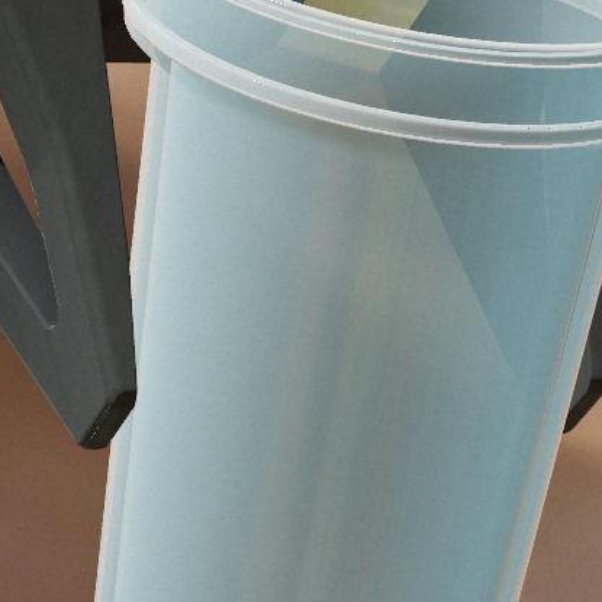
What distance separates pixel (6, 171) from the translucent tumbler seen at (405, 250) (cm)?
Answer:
7.5 centimeters
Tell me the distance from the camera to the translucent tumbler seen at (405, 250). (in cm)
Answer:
50.1 centimeters
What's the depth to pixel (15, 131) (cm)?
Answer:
52.7 centimeters
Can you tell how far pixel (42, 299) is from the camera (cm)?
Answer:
53.6 centimeters
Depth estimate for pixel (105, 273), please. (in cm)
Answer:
52.0 centimeters
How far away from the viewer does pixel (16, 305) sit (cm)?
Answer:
53.8 centimeters
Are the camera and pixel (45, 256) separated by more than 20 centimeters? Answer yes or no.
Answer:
Yes
